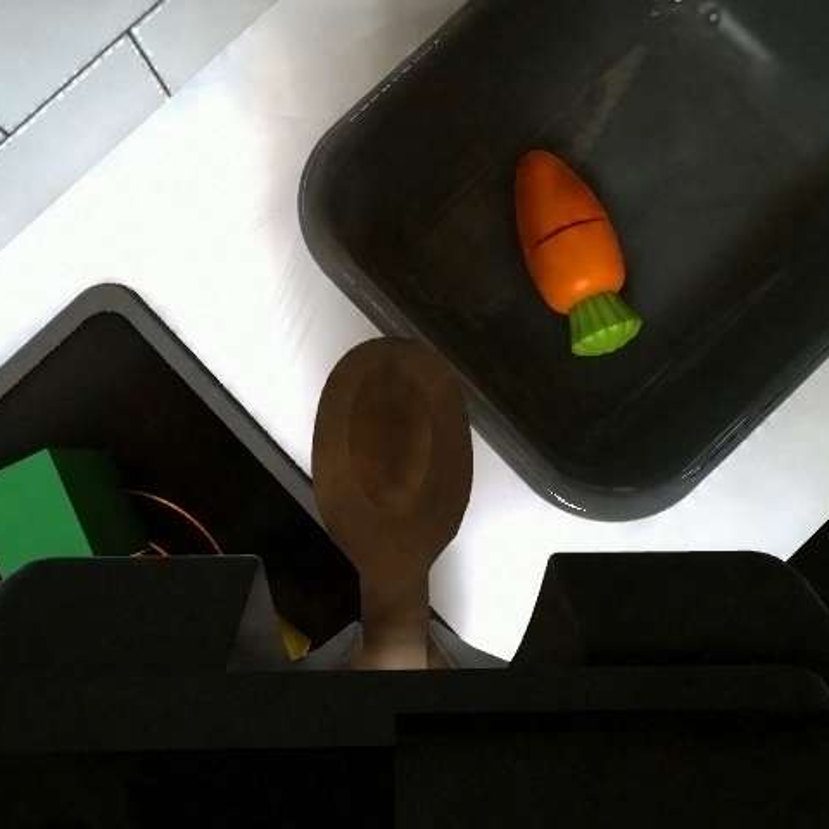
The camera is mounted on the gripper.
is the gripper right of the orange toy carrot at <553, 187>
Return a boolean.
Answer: False
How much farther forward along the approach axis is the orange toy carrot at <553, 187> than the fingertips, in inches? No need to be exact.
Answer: 6 inches.
